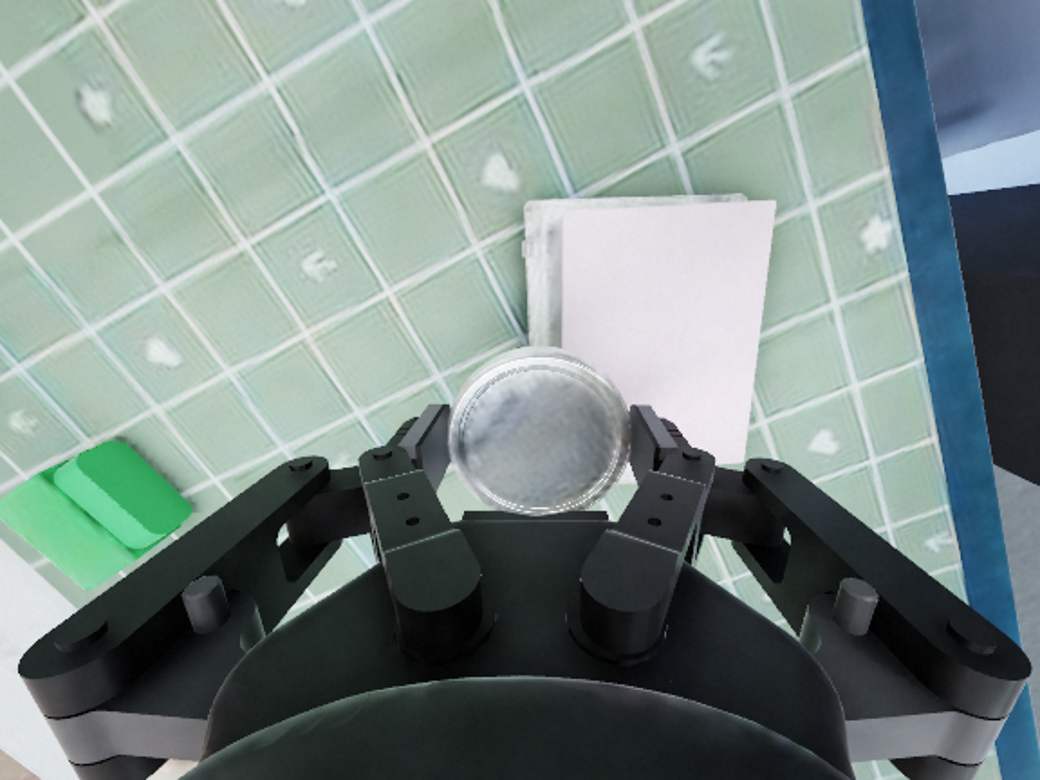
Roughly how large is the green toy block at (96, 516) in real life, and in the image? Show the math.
True span ≈ 6.2 cm
Edge pixels: (57, 464), (132, 563)
Apparent span = √((132 - 57)² + (563 - 464)²) = 124 px
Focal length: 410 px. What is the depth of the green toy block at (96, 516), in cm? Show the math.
Depth = focal length · true span / apparent span = 410 · 6.2 / 124 = 20.5 cm
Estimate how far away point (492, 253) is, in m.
0.196
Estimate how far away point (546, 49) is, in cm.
17.0
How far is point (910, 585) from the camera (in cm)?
6.8
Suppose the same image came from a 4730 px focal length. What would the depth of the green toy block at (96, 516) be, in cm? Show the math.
Depth = focal length · true span / apparent span = 4730 · 6.2 / 124 = 236.5 cm
